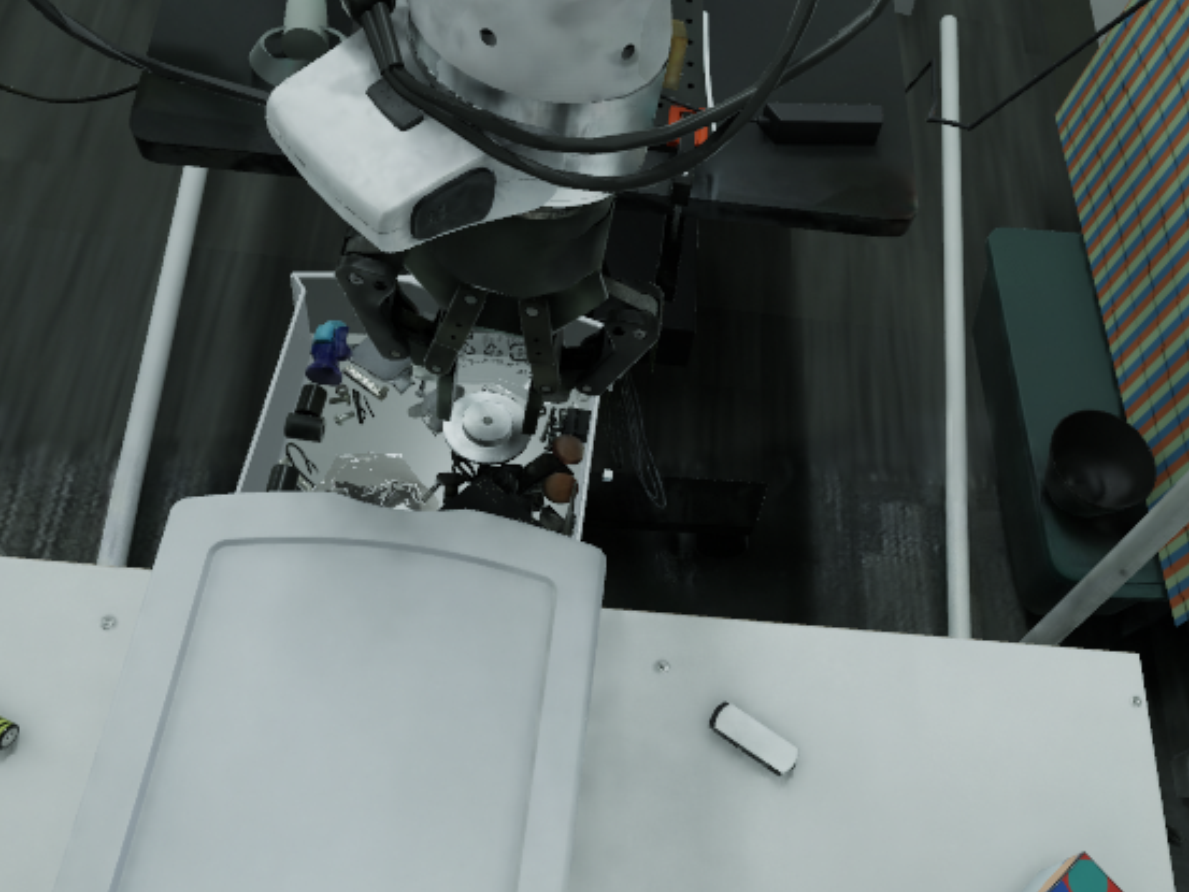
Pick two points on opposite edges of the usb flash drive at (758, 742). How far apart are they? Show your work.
Actual size ≈ 5.5 cm
Endpoints: (713, 711), (794, 767)
Apparent size = √((794 − 713)² + (767 − 711)²) = 98 px
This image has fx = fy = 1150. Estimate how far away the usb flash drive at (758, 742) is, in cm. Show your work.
Distance from the camera = focal length × actual size / apparent size = 1150 × 5.5 / 98 = 64.5 cm
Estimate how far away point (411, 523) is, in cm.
48.8
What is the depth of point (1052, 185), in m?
2.13
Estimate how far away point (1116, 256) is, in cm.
168.5
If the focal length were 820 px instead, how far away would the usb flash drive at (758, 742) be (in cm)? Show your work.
Distance from the camera = focal length × actual size / apparent size = 820 × 5.5 / 98 = 46.0 cm
